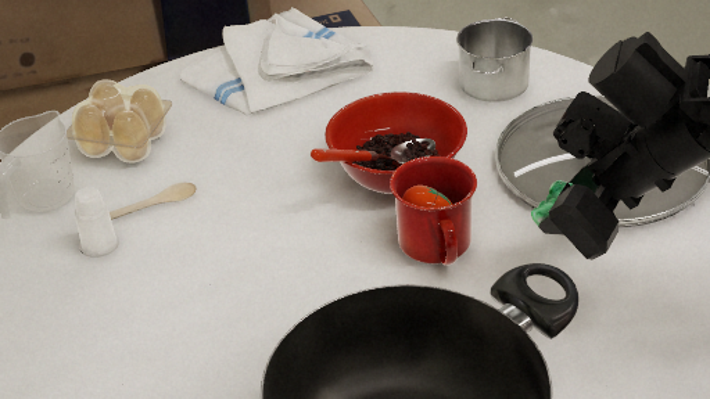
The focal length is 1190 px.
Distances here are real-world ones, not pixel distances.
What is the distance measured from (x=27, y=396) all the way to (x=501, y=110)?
2.206 ft

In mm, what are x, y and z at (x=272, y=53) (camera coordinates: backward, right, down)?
(-1552, -108, -191)

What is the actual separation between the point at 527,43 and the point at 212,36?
2.176ft

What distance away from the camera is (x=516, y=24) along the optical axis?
4.963 ft

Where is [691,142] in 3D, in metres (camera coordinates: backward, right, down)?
(-1.044, 0.295, -0.051)

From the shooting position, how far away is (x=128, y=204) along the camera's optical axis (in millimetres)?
1373

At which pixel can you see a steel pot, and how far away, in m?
[497,65], 1.460 m

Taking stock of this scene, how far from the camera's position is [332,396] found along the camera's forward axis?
3.635 ft

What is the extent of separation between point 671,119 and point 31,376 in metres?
0.656

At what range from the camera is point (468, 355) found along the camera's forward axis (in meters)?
1.109

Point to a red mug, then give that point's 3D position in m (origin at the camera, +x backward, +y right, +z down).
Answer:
(422, 236), at (-1.236, 0.070, 0.038)

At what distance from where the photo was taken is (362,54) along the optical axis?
5.184 feet

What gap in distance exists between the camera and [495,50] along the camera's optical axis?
5.083 feet

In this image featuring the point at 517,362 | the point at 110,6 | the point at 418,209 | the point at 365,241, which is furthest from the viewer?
the point at 110,6

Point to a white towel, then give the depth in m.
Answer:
(253, 78), 1.546 m

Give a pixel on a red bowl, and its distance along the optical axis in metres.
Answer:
(443, 118), 1.401 metres

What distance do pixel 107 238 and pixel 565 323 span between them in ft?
1.726

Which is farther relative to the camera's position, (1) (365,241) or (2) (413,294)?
(1) (365,241)

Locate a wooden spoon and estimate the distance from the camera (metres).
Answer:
(171, 193), 1.381 metres

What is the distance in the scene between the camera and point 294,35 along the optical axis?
5.358ft

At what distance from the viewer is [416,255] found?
1257mm

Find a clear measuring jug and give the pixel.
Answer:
(32, 161)

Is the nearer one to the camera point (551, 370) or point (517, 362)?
point (517, 362)
